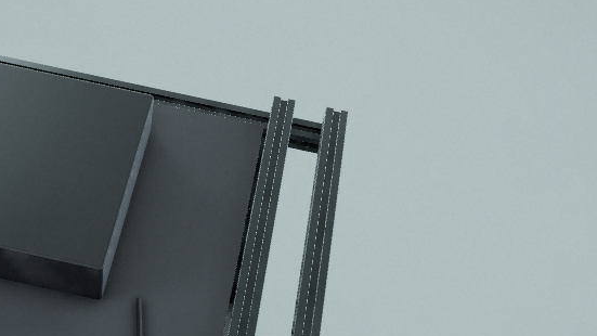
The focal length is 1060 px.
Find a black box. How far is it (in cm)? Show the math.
Location: (26, 180)
Edges: (4, 279), (50, 73)
Size in pixels = √((50 - 4)² + (279 - 73)²) = 211 px
True size ≈ 26.8 cm
Distance = focal length × true size / size in pixels = 1060 × 26.8 / 211 = 134.6 cm
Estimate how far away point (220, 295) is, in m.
1.241
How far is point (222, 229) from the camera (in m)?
1.303
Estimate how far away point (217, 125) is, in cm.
141.3
